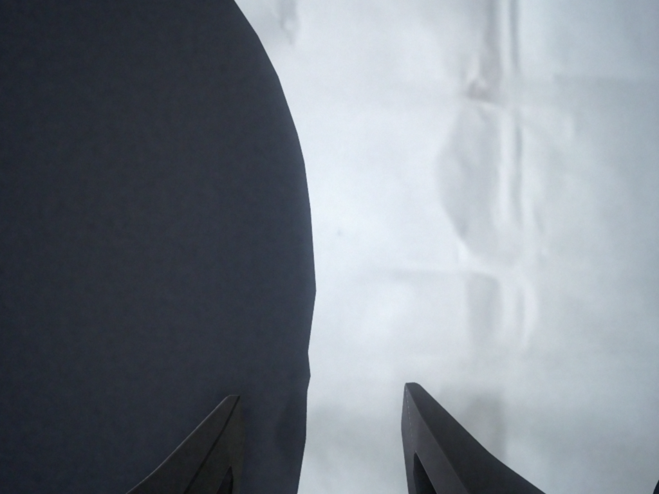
Image vertical correction to aim the gripper at the spot at column 464, row 76 ... Up
tool tip to the spot at column 464, row 76 along axis ... 48 millimeters
shift to point the gripper at the spot at column 125, row 26 ... 53 millimeters left / 81 millimeters up
distance, fingertips to the spot at column 275, row 367 ... 20 millimeters
TCP lateral offset to the spot at column 464, row 76 ... 37 millimeters right
depth to the spot at column 125, row 26 ... 125 millimeters
